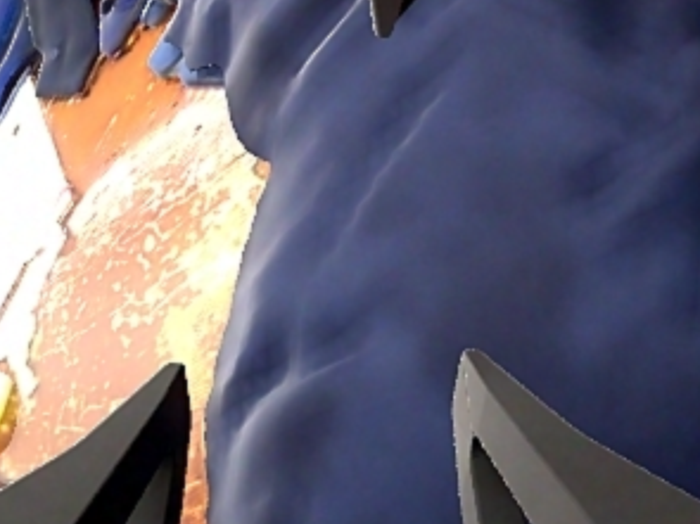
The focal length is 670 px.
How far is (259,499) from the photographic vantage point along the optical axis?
299mm

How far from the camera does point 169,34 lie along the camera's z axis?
50.0 centimetres

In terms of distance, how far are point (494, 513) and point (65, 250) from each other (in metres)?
0.521

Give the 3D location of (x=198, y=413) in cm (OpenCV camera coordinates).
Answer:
(-9.1, 9.4, 39.3)

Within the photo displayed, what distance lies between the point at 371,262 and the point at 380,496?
9.8 cm

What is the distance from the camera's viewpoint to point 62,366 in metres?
0.492

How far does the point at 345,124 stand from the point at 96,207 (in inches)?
11.79

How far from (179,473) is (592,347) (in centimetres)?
16.3

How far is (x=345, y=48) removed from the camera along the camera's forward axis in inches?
12.81

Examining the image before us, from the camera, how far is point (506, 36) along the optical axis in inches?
10.48

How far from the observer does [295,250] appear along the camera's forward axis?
0.324 metres

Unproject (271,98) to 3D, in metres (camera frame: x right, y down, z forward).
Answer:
(-0.047, -0.098, 0.389)

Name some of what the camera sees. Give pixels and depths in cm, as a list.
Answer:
- white sheet (10, 216): 60.5 cm
- dark grey cloth (58, 27): 62.2 cm

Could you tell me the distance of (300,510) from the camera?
0.277 metres

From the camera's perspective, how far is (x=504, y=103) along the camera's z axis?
26.8cm
